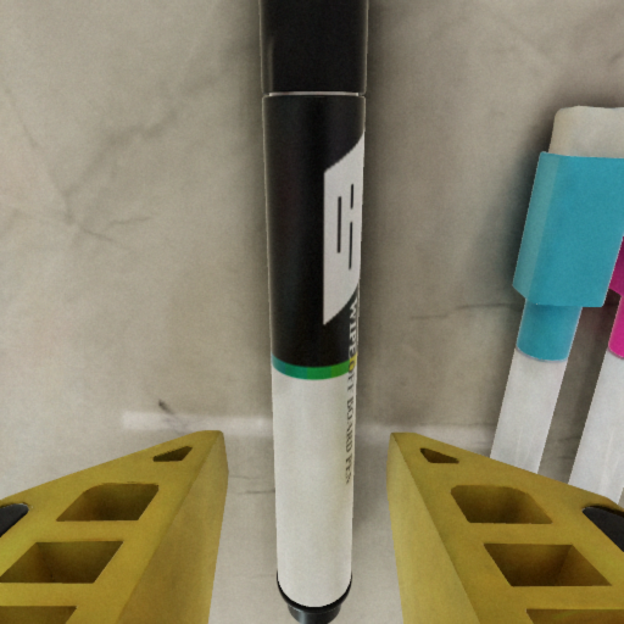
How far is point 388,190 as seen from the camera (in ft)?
0.273

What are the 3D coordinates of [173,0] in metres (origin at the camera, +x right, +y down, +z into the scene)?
(-0.021, -0.048, 0.073)

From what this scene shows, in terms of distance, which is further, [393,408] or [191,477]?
[393,408]

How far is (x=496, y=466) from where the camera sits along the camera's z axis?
0.074 meters

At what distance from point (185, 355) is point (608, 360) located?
81 mm

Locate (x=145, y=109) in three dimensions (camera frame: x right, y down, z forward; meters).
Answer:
(-0.028, -0.034, 0.079)

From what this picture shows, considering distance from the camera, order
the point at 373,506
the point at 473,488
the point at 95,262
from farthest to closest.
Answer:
the point at 373,506 → the point at 95,262 → the point at 473,488

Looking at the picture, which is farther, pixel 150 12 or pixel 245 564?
pixel 245 564

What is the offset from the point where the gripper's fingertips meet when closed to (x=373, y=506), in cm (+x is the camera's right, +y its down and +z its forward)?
(1.6, 1.8, 1.6)

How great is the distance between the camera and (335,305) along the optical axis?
7.5cm

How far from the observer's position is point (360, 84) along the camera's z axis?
66 mm

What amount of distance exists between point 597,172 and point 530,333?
0.093ft

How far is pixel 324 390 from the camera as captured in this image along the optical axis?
0.080 metres

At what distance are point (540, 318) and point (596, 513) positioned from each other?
0.108 feet

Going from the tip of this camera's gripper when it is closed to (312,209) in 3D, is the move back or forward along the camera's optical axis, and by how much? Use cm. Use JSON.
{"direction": "back", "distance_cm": 2.5}

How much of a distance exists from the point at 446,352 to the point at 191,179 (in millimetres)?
59

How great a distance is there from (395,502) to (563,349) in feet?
0.133

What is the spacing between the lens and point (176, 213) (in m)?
0.086

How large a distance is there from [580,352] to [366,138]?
6.0 centimetres

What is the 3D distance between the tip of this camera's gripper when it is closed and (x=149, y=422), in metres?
0.036

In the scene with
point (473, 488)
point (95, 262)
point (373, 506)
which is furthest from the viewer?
point (373, 506)

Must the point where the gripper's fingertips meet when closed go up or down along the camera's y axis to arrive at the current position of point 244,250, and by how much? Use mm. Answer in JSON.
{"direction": "up", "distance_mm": 39}

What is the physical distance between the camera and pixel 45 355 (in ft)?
0.320

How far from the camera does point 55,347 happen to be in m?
0.097

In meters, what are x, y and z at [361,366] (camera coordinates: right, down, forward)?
(0.010, 0.011, 0.096)

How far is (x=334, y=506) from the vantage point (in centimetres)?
9.0

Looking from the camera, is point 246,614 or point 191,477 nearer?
point 191,477
